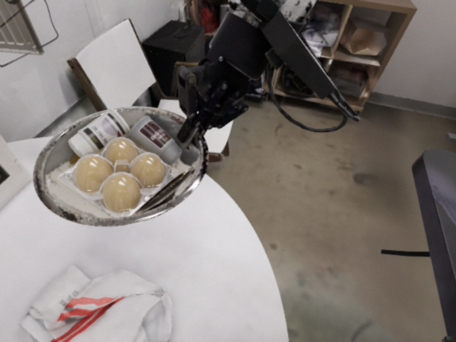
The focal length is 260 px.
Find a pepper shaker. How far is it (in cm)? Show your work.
Location: (143, 136)
Endpoints: (134, 124), (178, 158)
Size in the image = √((178 - 134)² + (158 - 124)²) = 56 px
Physical size ≈ 7.3 cm
Distance from the camera = focal length × physical size / size in the image = 260 × 7.3 / 56 = 33.9 cm
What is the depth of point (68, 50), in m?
0.958
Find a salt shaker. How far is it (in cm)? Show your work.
Location: (90, 138)
Endpoints: (76, 153), (123, 118)
Size in the image = √((123 - 76)² + (153 - 118)²) = 59 px
Physical size ≈ 7.2 cm
Distance from the camera = focal length × physical size / size in the image = 260 × 7.2 / 59 = 31.7 cm
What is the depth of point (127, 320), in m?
0.376
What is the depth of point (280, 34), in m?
0.225
